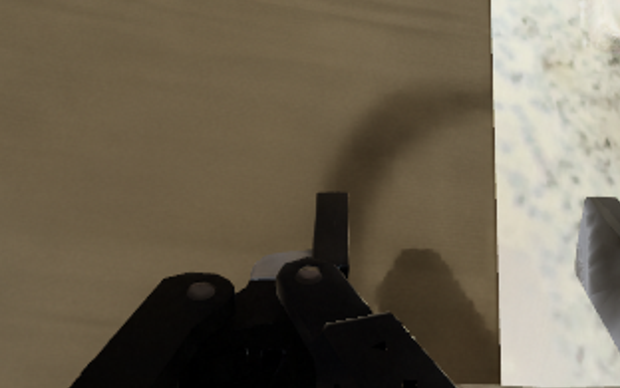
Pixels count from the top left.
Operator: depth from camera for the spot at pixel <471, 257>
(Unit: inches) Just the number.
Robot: 8.1
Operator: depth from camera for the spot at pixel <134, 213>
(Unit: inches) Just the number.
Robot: 7.7
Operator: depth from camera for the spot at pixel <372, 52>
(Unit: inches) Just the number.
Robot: 8.8
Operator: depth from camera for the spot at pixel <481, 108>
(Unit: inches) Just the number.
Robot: 8.8
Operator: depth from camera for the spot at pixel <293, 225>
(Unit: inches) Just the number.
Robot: 7.9
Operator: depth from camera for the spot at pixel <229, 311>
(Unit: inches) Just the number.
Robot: 4.6
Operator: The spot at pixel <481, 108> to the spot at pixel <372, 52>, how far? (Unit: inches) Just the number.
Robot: 1.6
